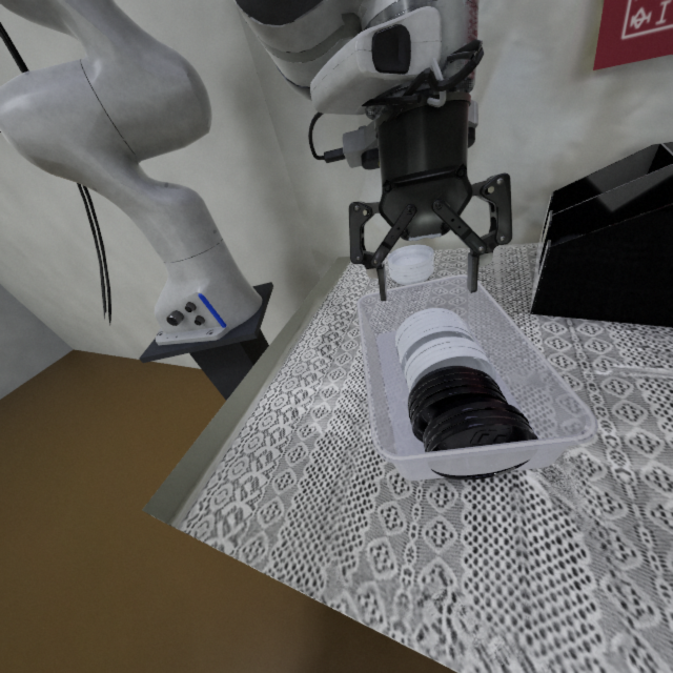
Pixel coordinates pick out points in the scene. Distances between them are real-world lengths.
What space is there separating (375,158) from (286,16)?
0.142m

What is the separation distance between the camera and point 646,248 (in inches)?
10.98

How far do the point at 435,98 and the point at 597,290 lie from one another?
11.47 inches

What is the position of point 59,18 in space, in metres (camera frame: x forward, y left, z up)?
(0.306, 0.309, 0.355)

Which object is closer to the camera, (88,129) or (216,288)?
(88,129)

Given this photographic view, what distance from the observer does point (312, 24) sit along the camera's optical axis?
0.199 m

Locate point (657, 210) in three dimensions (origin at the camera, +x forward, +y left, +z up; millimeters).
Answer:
(258, -303, 118)

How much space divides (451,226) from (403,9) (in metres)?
0.148

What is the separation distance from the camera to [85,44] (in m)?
0.315

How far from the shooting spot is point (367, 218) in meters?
0.268

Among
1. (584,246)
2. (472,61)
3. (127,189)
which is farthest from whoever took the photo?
(127,189)

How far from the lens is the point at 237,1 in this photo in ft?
0.640

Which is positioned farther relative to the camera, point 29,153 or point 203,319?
point 203,319

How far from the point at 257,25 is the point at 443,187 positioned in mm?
187

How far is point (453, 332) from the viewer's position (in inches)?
11.65

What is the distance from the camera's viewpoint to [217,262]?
0.477 m

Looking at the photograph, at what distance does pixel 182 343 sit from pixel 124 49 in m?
0.407

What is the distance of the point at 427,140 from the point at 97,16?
0.402 meters

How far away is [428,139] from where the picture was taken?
0.212 meters

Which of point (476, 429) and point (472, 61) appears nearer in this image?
point (472, 61)

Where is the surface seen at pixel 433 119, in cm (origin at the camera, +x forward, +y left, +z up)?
(20.6, -7.3, 16.4)

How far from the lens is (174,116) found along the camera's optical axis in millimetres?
364

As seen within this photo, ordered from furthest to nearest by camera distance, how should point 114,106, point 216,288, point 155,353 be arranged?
point 155,353
point 216,288
point 114,106
